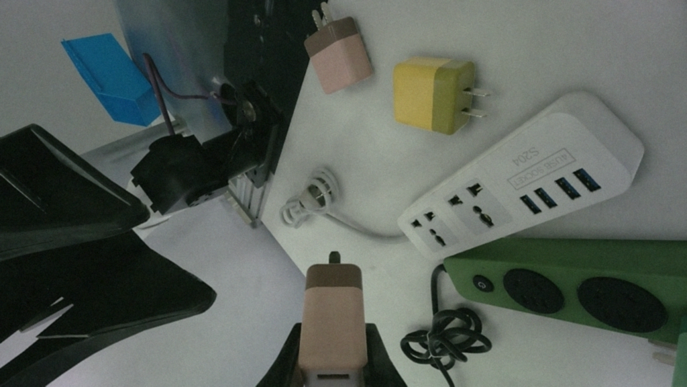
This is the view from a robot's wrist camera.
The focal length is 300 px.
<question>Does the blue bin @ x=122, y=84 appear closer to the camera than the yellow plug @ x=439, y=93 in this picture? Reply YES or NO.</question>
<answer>NO</answer>
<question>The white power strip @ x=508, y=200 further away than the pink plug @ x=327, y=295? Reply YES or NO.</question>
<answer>YES</answer>
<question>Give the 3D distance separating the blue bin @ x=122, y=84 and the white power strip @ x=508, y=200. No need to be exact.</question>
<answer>86 cm</answer>
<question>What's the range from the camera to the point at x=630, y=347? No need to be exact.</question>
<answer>21 cm</answer>
